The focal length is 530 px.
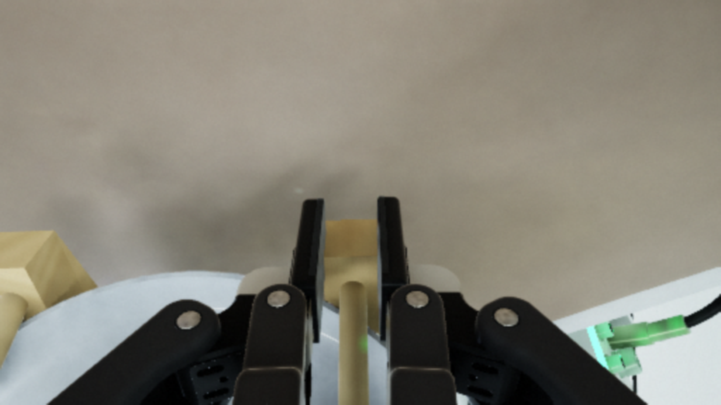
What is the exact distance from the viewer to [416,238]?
0.24 metres

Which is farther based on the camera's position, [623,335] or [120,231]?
[623,335]

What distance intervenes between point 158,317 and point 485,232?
0.523 feet

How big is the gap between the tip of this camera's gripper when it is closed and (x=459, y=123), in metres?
0.06

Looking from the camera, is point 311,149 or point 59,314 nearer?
point 59,314

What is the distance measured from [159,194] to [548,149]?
0.502 ft

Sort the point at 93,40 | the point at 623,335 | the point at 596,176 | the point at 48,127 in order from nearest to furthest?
the point at 93,40 < the point at 48,127 < the point at 596,176 < the point at 623,335

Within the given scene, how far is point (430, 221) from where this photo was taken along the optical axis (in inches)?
9.07

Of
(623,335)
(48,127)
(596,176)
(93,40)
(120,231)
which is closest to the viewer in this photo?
(93,40)

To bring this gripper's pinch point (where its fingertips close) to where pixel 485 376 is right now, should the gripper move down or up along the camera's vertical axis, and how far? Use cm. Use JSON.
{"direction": "down", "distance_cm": 3.1}

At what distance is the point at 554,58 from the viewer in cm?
16.7

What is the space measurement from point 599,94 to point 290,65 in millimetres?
103

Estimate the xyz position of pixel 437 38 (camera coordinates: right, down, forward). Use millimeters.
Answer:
(23, -50, 161)

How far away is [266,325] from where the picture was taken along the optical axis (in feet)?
0.36

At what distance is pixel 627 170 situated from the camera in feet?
0.68

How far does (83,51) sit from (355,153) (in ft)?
0.31

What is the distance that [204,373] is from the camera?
114 millimetres

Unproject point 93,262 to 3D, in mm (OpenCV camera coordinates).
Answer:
(-126, 28, 251)

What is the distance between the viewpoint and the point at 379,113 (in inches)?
7.20

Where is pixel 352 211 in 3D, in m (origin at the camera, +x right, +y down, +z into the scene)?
(-0.003, 0.004, 0.224)

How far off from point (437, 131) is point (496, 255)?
3.45 inches

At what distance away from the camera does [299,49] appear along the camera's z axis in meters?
0.16

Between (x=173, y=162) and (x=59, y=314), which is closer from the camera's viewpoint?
(x=59, y=314)

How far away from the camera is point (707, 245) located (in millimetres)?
247

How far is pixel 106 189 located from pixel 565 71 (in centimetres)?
17.6

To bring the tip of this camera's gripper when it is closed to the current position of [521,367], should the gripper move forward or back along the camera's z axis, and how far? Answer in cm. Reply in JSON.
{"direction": "back", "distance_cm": 5.5}

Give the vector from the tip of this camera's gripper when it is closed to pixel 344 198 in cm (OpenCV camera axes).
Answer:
(-0.4, -0.8, 5.7)
